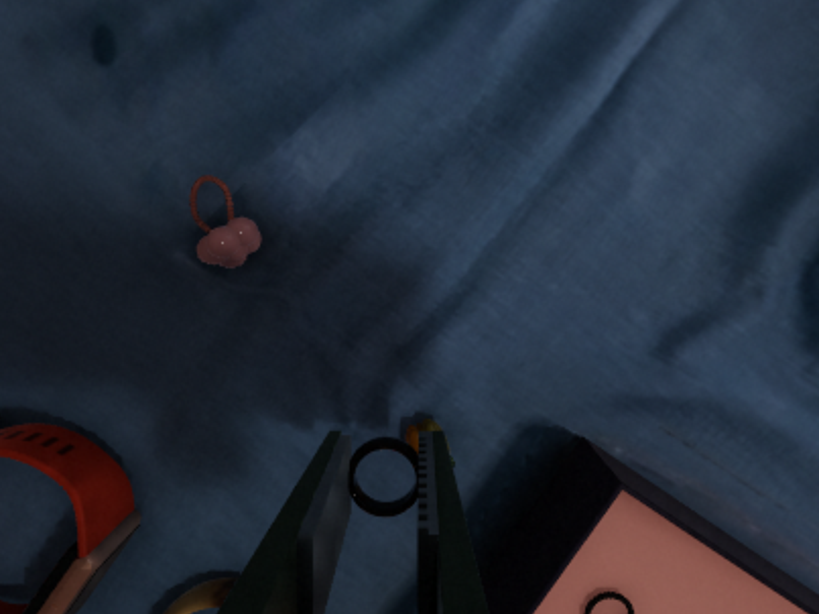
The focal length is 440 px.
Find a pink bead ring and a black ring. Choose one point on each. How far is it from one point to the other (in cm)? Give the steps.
Pink bead ring: pixel (220, 242), depth ≈ 14.0 cm
Black ring: pixel (364, 450), depth ≈ 12.3 cm
Gap in the image plane ≈ 7.5 cm
Depth gap = 14.0 − 12.3 = 1.7 cm
Total distance = √(gap in the image plane² + depth gap²) = √(7.5² + 1.7²) = 7.7 cm
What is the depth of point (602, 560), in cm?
16.8
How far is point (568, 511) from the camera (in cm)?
15.0
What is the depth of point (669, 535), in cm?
16.8
